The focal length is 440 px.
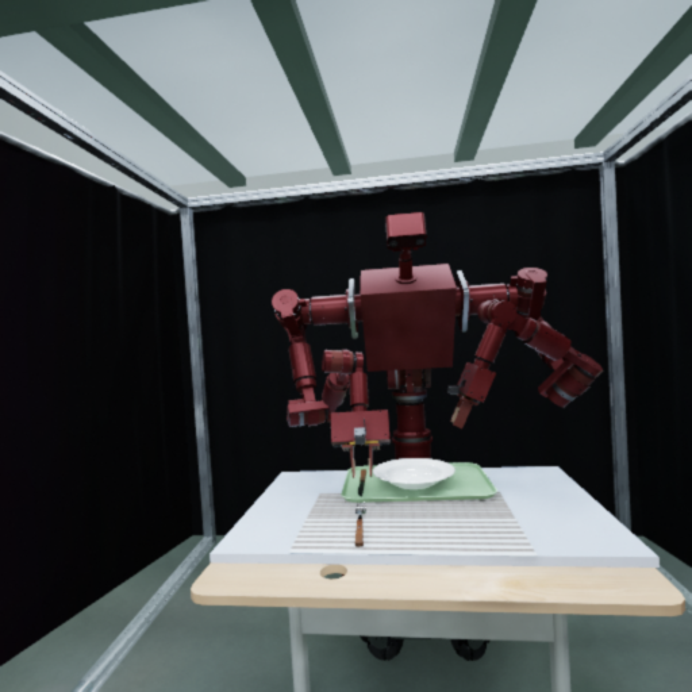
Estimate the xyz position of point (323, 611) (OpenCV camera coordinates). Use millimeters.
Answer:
(-62, 737, 1215)

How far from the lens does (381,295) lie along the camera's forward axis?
1.313 metres

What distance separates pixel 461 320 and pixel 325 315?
17.00 inches

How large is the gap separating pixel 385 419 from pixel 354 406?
0.288 feet

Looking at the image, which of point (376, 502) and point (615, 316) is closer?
point (376, 502)

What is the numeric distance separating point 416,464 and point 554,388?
0.422 meters

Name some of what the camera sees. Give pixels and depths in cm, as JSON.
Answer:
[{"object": "white deep plate", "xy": [404, 473], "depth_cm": 121.7}, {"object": "striped placemat", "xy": [404, 534], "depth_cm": 87.9}]

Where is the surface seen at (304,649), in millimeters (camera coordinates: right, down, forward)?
(-116, 855, 1235)

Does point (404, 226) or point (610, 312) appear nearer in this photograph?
point (404, 226)

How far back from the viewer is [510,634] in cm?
114.8

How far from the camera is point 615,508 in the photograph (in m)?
2.104

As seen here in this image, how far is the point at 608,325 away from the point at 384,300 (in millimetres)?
1350

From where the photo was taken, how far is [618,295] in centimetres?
203.1

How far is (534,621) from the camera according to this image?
1.139m

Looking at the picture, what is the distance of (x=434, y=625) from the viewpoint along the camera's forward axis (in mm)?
1175

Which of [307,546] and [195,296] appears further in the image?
[195,296]

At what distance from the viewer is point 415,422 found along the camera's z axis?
154.5 centimetres

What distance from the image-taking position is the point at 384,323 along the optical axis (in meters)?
1.372
